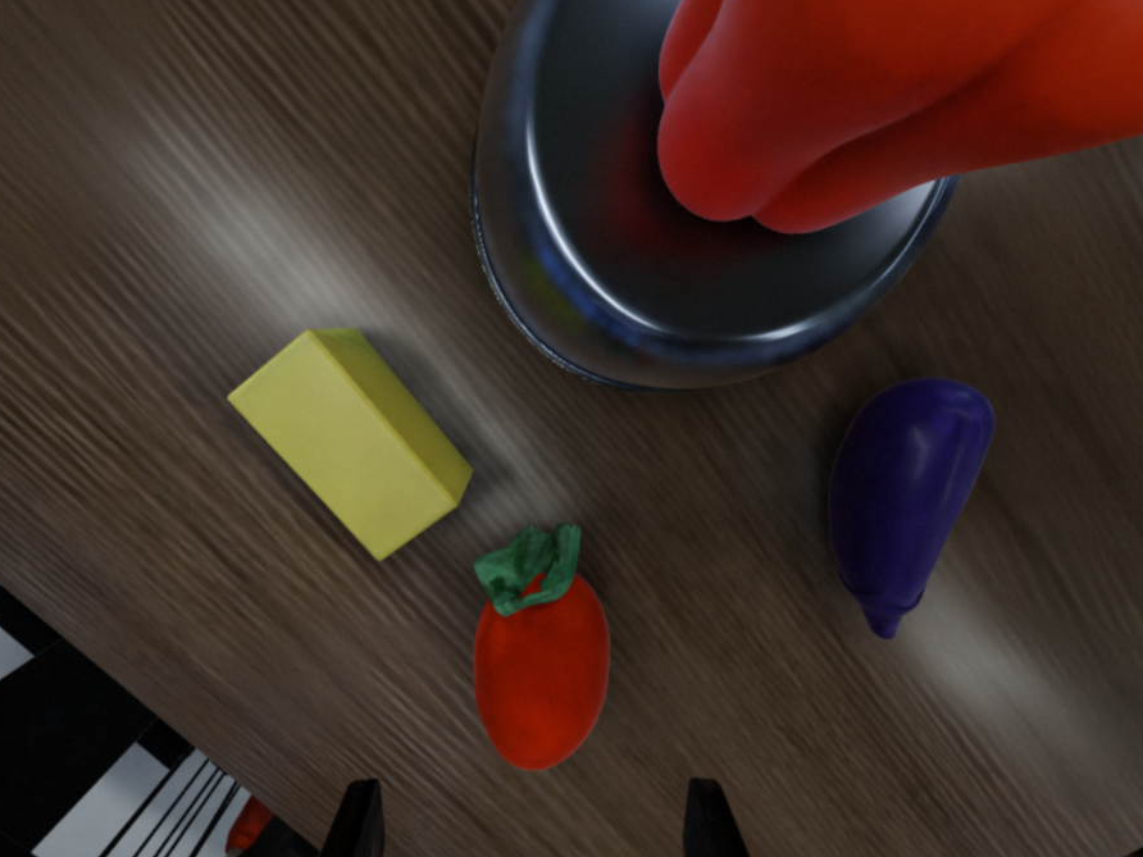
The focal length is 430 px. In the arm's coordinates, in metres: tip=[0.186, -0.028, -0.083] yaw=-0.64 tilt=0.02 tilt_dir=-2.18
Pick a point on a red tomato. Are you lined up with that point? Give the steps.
Red tomato: at (543, 684)
Spot straight below the gripper: (535, 741)
Offset right in the image: about 0.003 m
Offset up in the image: about 0.016 m
Image right, in the arm's axes = (cos(yaw), sin(yaw)) = (cos(-0.64), sin(-0.64)) = (0.802, -0.597)
Image up, in the arm's axes = (-sin(yaw), cos(yaw)) = (0.597, 0.802)
Move = offset right * image right + offset up * image up = 0.003 * (0.802, -0.597) + 0.016 * (0.597, 0.802) = (0.012, 0.011) m
New position = tip + move = (0.186, -0.028) + (0.012, 0.011) = (0.198, -0.017) m
Distance to move = sqrt(0.012^2 + 0.011^2) = 0.016 m
Lined up (within 0.02 m)? 0.016 < 0.02, so yes
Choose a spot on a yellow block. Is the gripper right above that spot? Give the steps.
Yellow block: at (331, 395)
Spot straight below the gripper: (535, 741)
Offset right in the image: about -0.052 m
Offset up in the image: about 0.090 m
Image right, in the arm's axes = (cos(yaw), sin(yaw)) = (cos(-0.64), sin(-0.64)) = (0.802, -0.597)
Image up, in the arm's axes = (-sin(yaw), cos(yaw)) = (0.597, 0.802)
Move = offset right * image right + offset up * image up = -0.052 * (0.802, -0.597) + 0.090 * (0.597, 0.802) = (0.012, 0.103) m
New position = tip + move = (0.186, -0.028) + (0.012, 0.103) = (0.198, 0.075) m
Distance to move = sqrt(0.012^2 + 0.103^2) = 0.104 m
Lined up (within 0.02 m)? 0.104 >= 0.02, so no
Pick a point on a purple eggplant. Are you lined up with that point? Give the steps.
Purple eggplant: at (877, 550)
Spot straight below the gripper: (535, 741)
Offset right in the image: about 0.101 m
Offset up in the image: about 0.042 m
Image right, in the arm's axes = (cos(yaw), sin(yaw)) = (cos(-0.64), sin(-0.64)) = (0.802, -0.597)
Image up, in the arm's axes = (-sin(yaw), cos(yaw)) = (0.597, 0.802)
Move = offset right * image right + offset up * image up = 0.101 * (0.802, -0.597) + 0.042 * (0.597, 0.802) = (0.106, -0.027) m
New position = tip + move = (0.186, -0.028) + (0.106, -0.027) = (0.292, -0.055) m
Distance to move = sqrt(0.106^2 + (-0.027)^2) = 0.109 m
Lined up (within 0.02 m)? 0.109 >= 0.02, so no
